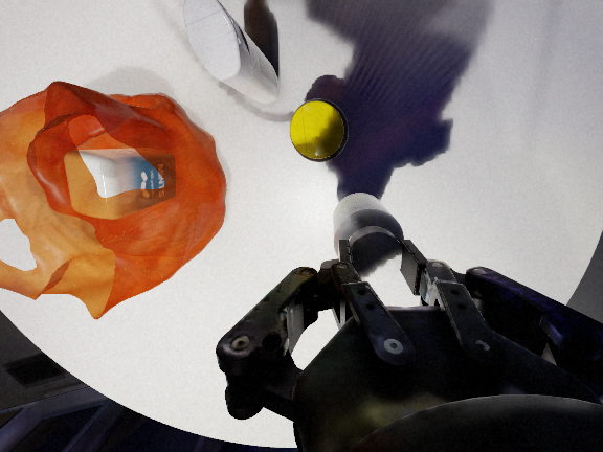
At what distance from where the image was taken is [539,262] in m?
0.29

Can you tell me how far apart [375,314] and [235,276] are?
30.8cm

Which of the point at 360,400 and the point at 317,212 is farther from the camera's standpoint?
the point at 317,212

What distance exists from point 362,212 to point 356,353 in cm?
11.4

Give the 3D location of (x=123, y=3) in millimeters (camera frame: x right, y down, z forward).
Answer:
(-175, -224, 258)

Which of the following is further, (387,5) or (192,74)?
(192,74)

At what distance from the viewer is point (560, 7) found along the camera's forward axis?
0.650 feet

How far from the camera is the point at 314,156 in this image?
178 millimetres

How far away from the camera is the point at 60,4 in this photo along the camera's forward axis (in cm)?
26.8

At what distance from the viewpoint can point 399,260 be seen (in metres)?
0.15

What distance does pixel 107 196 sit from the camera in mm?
227

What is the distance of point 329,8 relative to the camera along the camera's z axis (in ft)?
0.76

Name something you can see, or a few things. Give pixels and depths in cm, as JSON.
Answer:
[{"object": "white shampoo bottle", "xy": [257, 88], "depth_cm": 20.0}, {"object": "orange plastic bag", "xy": [142, 239], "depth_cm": 23.2}]

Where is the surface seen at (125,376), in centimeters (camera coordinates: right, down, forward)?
(-31.4, 27.4, 46.9)

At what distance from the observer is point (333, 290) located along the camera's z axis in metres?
0.12

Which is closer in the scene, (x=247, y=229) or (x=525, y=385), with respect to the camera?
(x=525, y=385)

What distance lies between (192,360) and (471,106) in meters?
0.56

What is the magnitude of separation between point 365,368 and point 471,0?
1.086ft
